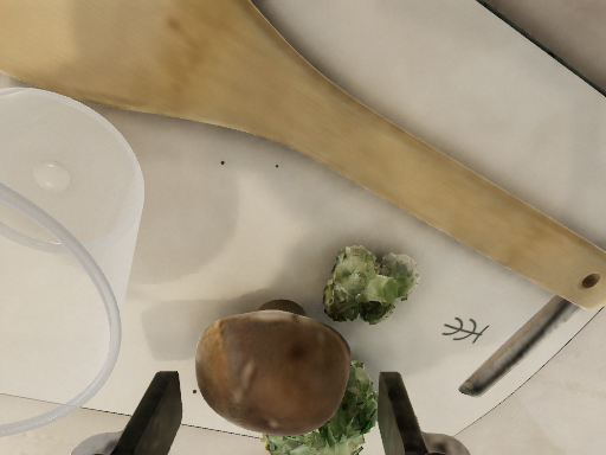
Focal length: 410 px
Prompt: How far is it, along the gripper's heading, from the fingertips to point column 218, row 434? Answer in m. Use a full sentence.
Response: Along where the gripper points, the separation between its tips and point column 218, row 434 is 0.052m.

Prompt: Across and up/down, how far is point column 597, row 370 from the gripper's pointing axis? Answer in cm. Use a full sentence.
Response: The alignment correction needed for point column 597, row 370 in the gripper's frame is 18.2cm to the right and 5.1cm down.

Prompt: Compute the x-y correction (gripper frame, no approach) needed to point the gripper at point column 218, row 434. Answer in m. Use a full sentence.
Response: To line the gripper up with point column 218, row 434 in its own frame, it should move 0.038m to the left and 0.074m down.

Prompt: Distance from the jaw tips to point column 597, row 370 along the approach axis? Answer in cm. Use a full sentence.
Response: The along-axis distance from the fingertips to point column 597, row 370 works out to 7.6cm.

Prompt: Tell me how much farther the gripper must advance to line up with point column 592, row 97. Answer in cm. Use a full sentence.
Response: The gripper's remaining advance to be level with point column 592, row 97 is 1.5cm.

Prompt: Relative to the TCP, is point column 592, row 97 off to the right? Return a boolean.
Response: true

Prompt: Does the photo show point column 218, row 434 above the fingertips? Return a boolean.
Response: False.

